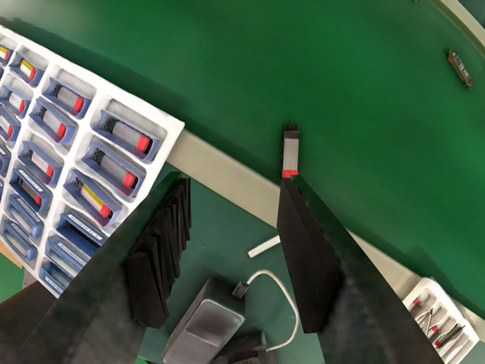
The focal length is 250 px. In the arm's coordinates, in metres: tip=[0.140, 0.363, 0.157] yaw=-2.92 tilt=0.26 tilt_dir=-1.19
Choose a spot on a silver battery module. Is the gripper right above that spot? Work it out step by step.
Silver battery module: at (289, 143)
Going straight down, the gripper lands at: (243, 171)
Offset right in the image ≈ 0.053 m
Offset up in the image ≈ 0.033 m
Image right, in the arm's axes = (cos(yaw), sin(yaw)) = (cos(-2.92), sin(-2.92)) = (-0.976, -0.220)
Image up, in the arm's axes = (-sin(yaw), cos(yaw)) = (0.220, -0.976)
Move = offset right · image right + offset up · image up = 0.053 · (-0.976, -0.220) + 0.033 · (0.220, -0.976) = (-0.044, -0.044) m
Goal = tip + move = (0.140, 0.363) + (-0.044, -0.044) = (0.096, 0.319) m
Length of the move = √((-0.044)² + (-0.044)²) = 0.062 m
Lined up (within 0.02 m)? 0.062 ≥ 0.02, so no
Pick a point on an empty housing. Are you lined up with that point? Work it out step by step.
Empty housing: at (59, 253)
Going straight down, the gripper lands at: (243, 171)
Offset right in the image ≈ -0.243 m
Offset up in the image ≈ -0.112 m
Image right, in the arm's axes = (cos(yaw), sin(yaw)) = (cos(-2.92), sin(-2.92)) = (-0.976, -0.220)
Image up, in the arm's axes = (-sin(yaw), cos(yaw)) = (0.220, -0.976)
Move = offset right · image right + offset up · image up = -0.243 · (-0.976, -0.220) + (-0.112) · (0.220, -0.976) = (0.213, 0.163) m
Goal = tip + move = (0.140, 0.363) + (0.213, 0.163) = (0.353, 0.526) m
Length of the move = √(0.213² + 0.163²) = 0.268 m
Lined up (within 0.02 m)? 0.268 ≥ 0.02, so no
